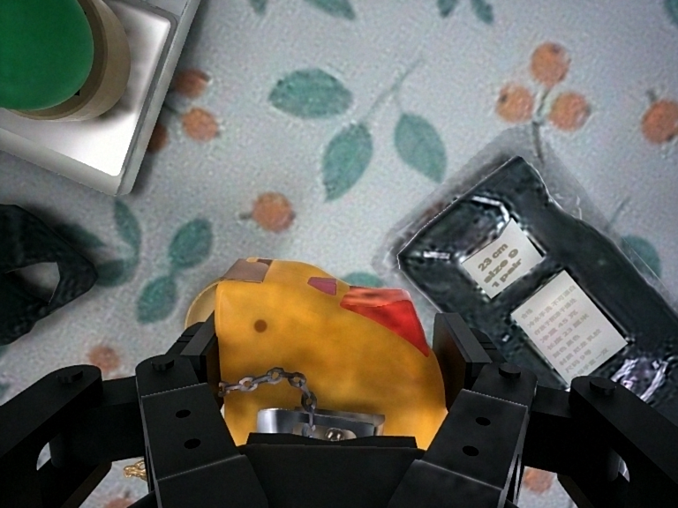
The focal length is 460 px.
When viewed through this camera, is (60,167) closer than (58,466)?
No

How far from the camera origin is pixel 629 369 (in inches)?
10.64

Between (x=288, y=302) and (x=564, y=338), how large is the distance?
20.3cm

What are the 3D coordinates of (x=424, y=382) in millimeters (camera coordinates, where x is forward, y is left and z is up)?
(127, -24, -36)

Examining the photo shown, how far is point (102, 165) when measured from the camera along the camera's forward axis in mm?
252

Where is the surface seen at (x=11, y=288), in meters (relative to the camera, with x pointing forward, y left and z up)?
(0.267, 0.190, -0.020)

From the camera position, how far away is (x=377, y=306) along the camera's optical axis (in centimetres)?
12.9

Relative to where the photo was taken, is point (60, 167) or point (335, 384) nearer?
point (335, 384)

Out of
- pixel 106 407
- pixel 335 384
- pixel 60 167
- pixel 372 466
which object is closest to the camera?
pixel 372 466

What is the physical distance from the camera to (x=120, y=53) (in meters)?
0.224

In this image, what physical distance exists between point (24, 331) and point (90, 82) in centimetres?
15.4

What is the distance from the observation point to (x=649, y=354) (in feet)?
0.880

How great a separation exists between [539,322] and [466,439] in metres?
0.210

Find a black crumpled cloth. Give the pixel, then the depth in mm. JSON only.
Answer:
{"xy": [19, 316], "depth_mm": 264}

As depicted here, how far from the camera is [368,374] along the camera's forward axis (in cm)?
12.5

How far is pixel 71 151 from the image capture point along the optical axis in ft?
0.821

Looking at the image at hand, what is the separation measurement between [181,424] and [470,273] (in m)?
0.206

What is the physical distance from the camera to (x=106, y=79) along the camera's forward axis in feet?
0.712
